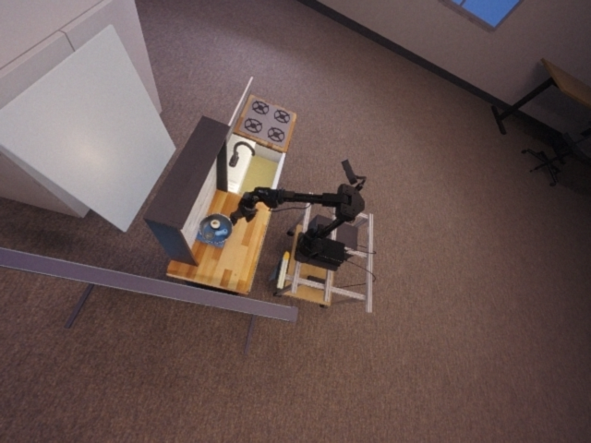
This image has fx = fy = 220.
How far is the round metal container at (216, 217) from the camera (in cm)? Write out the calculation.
Actual size ≈ 11.4 cm
Edges: (203, 218), (227, 237)
Apparent size = √((227 − 203)² + (237 − 218)²) = 31 px
Distance from the camera = focal length × actual size / apparent size = 220 × 11.4 / 31 = 80.9 cm
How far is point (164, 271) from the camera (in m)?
1.21
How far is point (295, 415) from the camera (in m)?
1.13
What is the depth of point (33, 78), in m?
0.74
